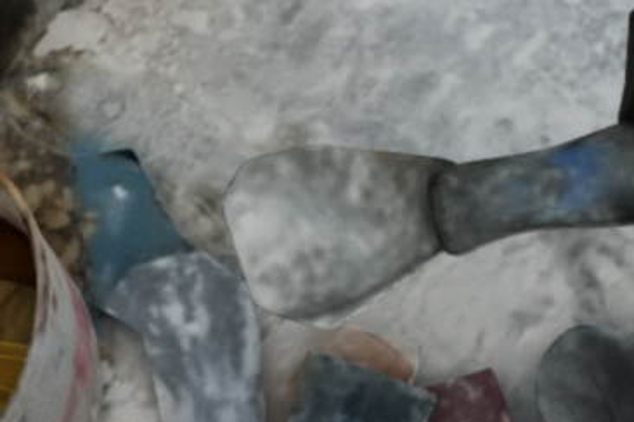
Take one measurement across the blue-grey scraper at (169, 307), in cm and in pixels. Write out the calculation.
Actual size ≈ 4.4 cm
Opposite edges: (129, 328), (233, 274)
Size in pixels = √((233 - 129)² + (328 - 274)²) = 117 px
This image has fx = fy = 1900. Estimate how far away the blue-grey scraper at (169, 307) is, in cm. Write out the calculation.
Depth = focal length · actual size / size in pixels = 1900 · 4.4 / 117 = 71.5 cm
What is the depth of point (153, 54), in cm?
79.9
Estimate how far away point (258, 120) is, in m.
0.780
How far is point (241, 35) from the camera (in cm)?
80.3
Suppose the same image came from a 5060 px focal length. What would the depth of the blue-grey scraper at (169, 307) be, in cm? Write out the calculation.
Depth = focal length · actual size / size in pixels = 5060 · 4.4 / 117 = 190.3 cm
